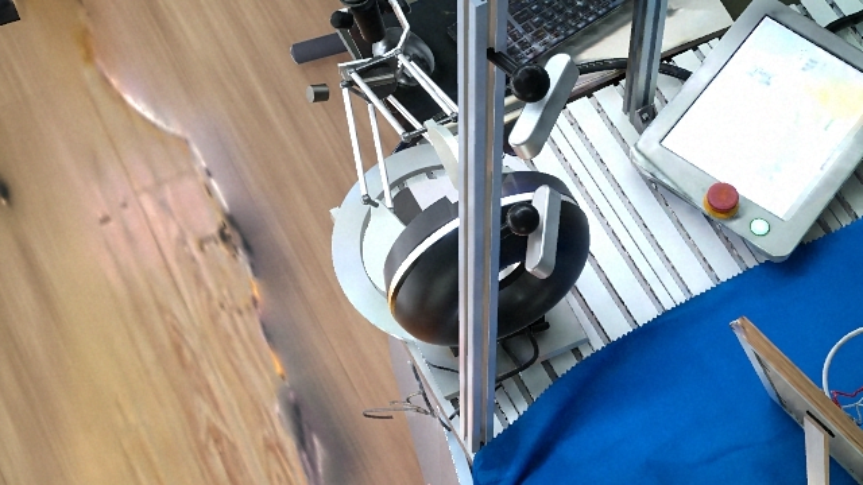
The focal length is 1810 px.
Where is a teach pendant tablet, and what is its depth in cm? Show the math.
Location: (804, 103)
Edges: (696, 70), (845, 182)
Size in pixels = sqrt((845 - 696)^2 + (182 - 70)^2) = 186 px
True size: about 24.0 cm
Depth = focal length * true size / size in pixels = 1810 * 24.0 / 186 = 233.5 cm
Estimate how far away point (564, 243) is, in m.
2.030
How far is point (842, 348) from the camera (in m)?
2.170
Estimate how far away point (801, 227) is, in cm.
220.7
